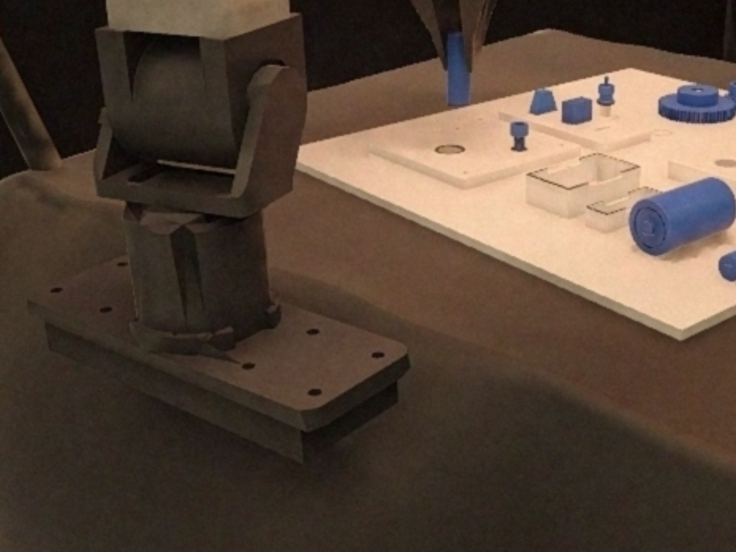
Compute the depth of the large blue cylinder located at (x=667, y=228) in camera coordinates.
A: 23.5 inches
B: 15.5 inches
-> A
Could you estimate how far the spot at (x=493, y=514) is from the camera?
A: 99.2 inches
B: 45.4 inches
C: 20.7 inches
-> C
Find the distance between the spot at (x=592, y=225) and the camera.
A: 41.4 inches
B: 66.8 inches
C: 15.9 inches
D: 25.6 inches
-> D
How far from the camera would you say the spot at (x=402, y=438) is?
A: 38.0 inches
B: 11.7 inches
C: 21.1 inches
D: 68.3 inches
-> C
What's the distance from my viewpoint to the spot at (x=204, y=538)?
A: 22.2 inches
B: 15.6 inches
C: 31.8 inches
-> A
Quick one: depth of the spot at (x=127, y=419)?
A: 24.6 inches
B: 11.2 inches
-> A
